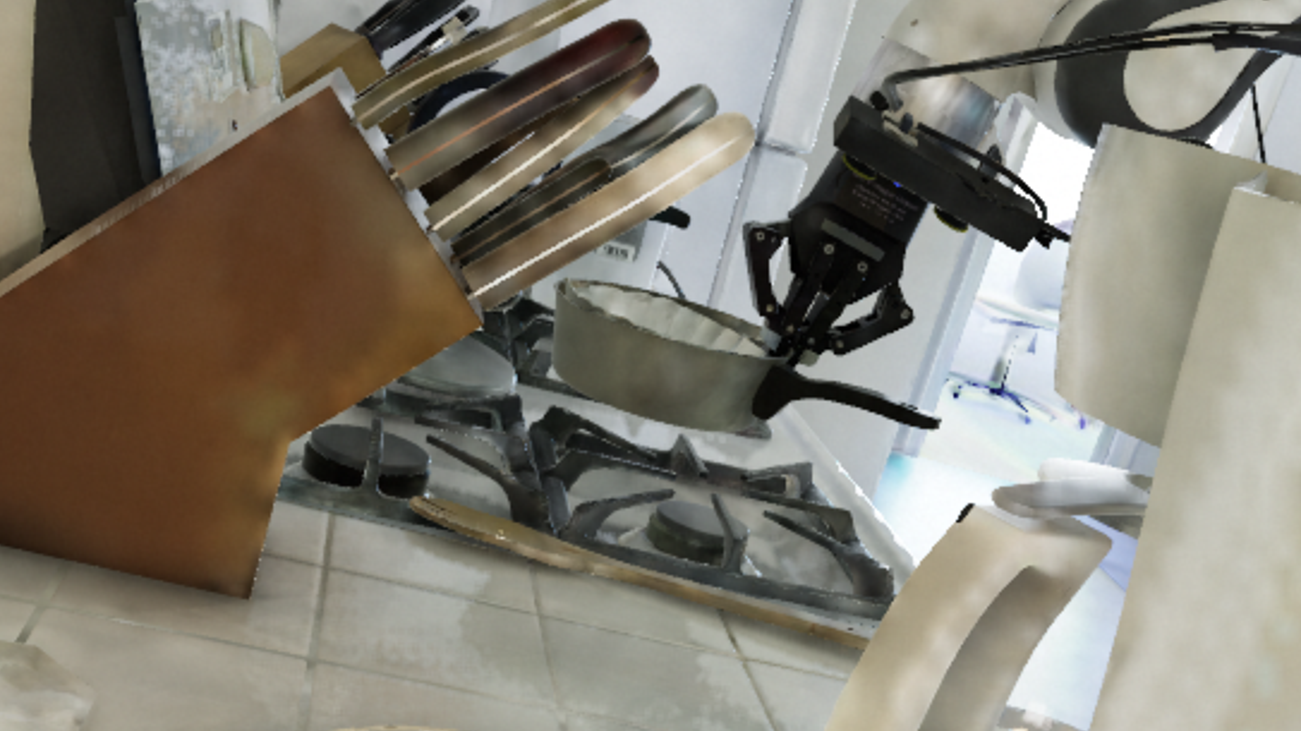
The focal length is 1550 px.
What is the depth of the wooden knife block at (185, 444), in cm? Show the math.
True size ≈ 15.6 cm
Edge pixels: (53, 247), (261, 558)
Apparent size = √((261 − 53)² + (558 − 247)²) = 374 px
Depth = focal length × true size / apparent size = 1550 × 15.6 / 374 = 64.7 cm
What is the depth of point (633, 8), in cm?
221.9
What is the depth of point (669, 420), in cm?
97.6
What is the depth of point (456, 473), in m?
1.12
